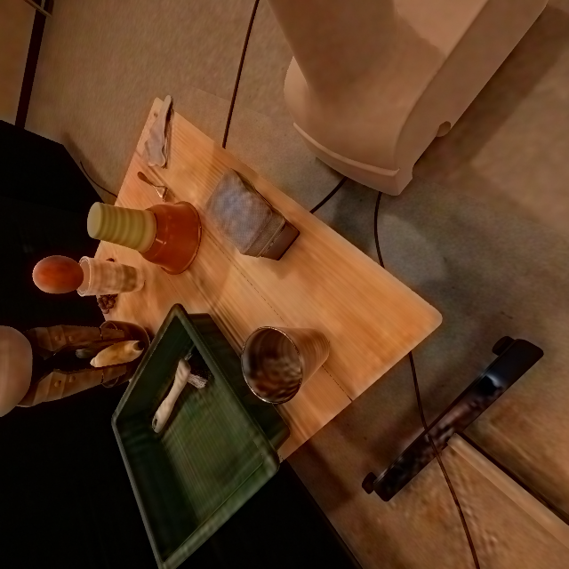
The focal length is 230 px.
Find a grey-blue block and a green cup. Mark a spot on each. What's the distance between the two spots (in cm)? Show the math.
Grey-blue block: pixel (237, 198), depth ≈ 30.0 cm
Green cup: pixel (124, 225), depth ≈ 38.0 cm
Offset across the image ≈ 20.7 cm
Depth offset = 38.0 - 30.0 = 8.0 cm
Total distance = sqrt(offset across the image^2 + depth offset^2) = sqrt(20.7^2 + 8.0^2) = 22.2 cm
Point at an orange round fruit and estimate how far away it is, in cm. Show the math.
Location: (53, 277)
Opposite edges: (58, 255), (58, 293)
Span in the image = 293 - 255 = 38 px
Actual span ≈ 7.3 cm
Depth = focal length * actual span / span in the image = 230 * 7.3 / 38 = 44.2 cm
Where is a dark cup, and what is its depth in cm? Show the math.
Location: (263, 357)
Opposite edges: (250, 389), (304, 327)
Span in the image = sqrt((304 - 250)^2 + (389 - 327)^2) = 82 px
Actual span ≈ 9.0 cm
Depth = focal length * actual span / span in the image = 230 * 9.0 / 82 = 25.2 cm
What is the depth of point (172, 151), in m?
0.525
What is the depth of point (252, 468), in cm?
35.1
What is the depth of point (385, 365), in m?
0.263
